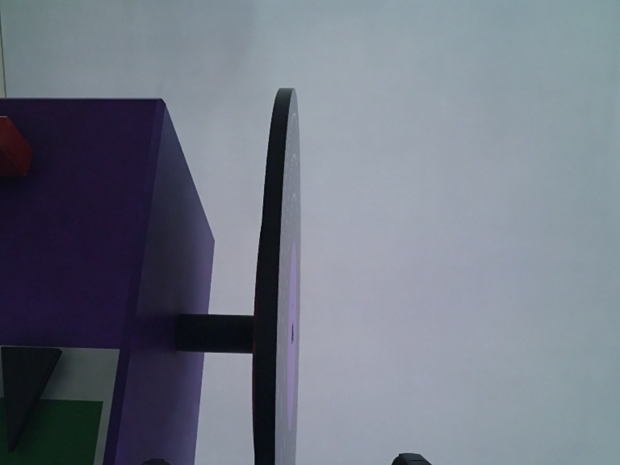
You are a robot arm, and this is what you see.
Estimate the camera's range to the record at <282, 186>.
5.2 inches

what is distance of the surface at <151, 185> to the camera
6.4 inches

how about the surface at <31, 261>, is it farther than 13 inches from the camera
no

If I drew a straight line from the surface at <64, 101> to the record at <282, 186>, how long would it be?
3.2 inches

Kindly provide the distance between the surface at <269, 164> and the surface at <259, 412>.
2.1 inches

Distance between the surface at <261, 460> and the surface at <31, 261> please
3.1 inches

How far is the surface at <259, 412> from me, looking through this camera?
4.7 inches

